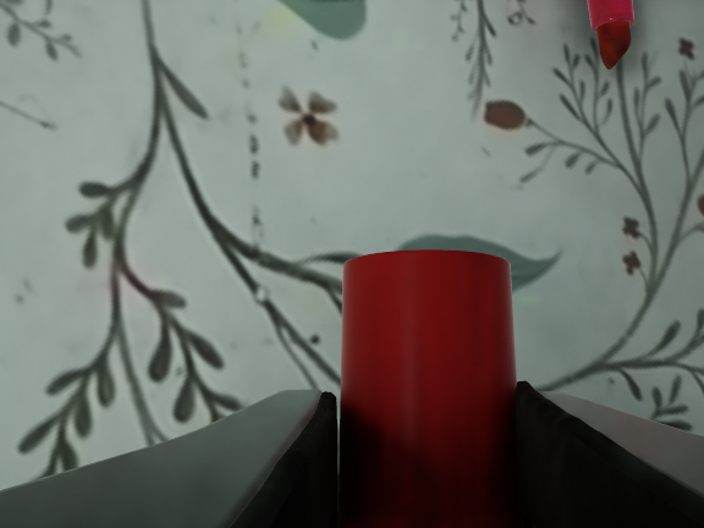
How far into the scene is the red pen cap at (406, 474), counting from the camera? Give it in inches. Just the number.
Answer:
3.3
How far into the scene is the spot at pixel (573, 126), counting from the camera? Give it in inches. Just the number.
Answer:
7.6
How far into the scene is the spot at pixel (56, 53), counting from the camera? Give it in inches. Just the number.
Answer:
6.4
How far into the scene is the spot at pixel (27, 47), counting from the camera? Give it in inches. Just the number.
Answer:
6.3
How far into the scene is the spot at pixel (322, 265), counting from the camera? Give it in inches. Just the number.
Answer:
6.8
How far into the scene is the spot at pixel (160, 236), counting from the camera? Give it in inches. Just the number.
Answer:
6.4
